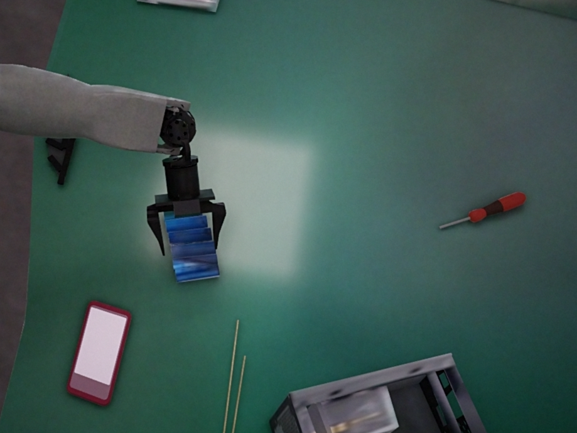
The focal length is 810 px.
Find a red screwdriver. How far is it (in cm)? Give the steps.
Position in the image: (518, 199)
Opposite edges: (439, 228), (525, 196)
Apparent size = sqrt((525 - 439)**2 + (228 - 196)**2) = 92 px
Physical size ~ 17.6 cm
Distance from the camera = focal length * physical size / apparent size = 810 * 17.6 / 92 = 155.0 cm
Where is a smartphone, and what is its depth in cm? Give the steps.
Position in the image: (104, 320)
Opposite edges: (86, 400), (111, 306)
Apparent size = sqrt((111 - 86)**2 + (400 - 306)**2) = 97 px
Physical size ~ 17.7 cm
Distance from the camera = focal length * physical size / apparent size = 810 * 17.7 / 97 = 147.8 cm
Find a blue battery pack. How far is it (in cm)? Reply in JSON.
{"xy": [187, 230], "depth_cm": 154.7}
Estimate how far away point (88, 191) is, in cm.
161.1
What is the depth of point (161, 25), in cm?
178.8
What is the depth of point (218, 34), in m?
1.774
